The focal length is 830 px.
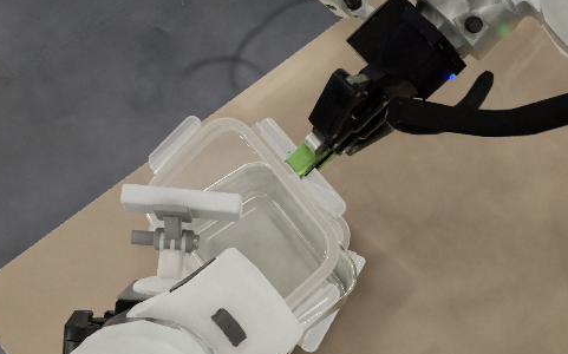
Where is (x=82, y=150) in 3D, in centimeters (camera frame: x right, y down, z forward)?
(-51.3, -6.8, 210.0)

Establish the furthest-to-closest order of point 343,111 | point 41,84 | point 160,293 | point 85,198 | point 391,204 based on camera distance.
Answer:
1. point 41,84
2. point 85,198
3. point 391,204
4. point 343,111
5. point 160,293

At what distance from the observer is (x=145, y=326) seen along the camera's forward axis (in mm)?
411

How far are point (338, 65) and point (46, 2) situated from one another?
58.44 inches

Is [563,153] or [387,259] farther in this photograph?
[563,153]

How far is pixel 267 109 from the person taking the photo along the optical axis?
1068 mm

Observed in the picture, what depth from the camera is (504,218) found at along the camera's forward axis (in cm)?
98.4

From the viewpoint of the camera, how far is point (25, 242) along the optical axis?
1978mm

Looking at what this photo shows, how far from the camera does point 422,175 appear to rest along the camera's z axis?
1.01 m

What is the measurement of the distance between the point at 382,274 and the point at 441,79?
0.30 metres

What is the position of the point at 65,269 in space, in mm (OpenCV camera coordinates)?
(-256, 109, 965)

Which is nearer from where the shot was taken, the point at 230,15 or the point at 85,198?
the point at 85,198

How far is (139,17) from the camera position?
2305mm

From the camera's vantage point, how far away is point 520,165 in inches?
40.10

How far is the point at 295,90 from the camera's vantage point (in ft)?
3.55

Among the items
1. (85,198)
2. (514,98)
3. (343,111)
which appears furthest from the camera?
(85,198)

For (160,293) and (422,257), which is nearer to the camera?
(160,293)

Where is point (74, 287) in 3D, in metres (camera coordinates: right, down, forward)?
(-0.242, 0.128, 0.954)

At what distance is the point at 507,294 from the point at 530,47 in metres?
0.35

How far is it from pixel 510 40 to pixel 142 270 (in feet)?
1.87

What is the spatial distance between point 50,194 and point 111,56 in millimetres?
436

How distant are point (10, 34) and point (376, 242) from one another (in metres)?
1.64

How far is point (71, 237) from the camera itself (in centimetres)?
98.5
